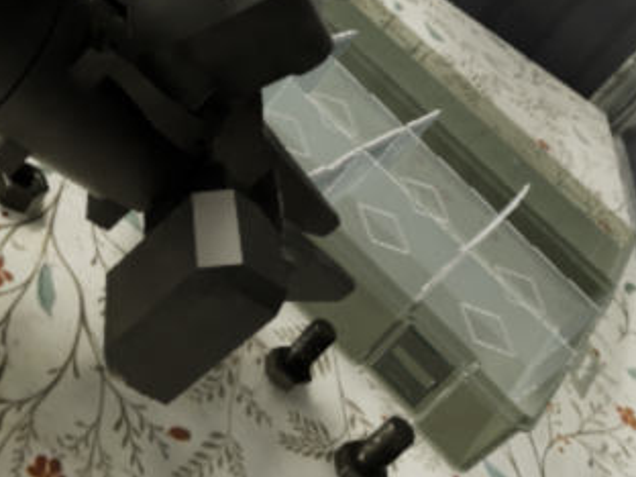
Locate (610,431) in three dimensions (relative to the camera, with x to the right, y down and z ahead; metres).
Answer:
(0.165, 0.109, 0.604)

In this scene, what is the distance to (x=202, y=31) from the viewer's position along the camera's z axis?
31.0cm

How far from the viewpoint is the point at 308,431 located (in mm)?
445

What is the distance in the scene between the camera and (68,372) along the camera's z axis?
1.261ft

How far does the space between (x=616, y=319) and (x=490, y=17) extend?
19.23 inches

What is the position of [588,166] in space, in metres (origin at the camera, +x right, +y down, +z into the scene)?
(0.234, -0.064, 0.913)

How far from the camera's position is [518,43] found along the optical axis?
112.2 cm

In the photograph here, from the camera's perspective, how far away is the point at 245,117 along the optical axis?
15.45 inches

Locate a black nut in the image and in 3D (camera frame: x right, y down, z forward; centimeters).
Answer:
(11,196), at (-12.9, -1.7, 42.0)

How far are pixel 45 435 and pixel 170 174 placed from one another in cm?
10.3

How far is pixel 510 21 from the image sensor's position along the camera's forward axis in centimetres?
110.9

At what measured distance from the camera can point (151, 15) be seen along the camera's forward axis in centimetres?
33.2

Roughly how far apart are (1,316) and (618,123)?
86.5 cm

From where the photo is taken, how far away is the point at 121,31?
1.084 ft
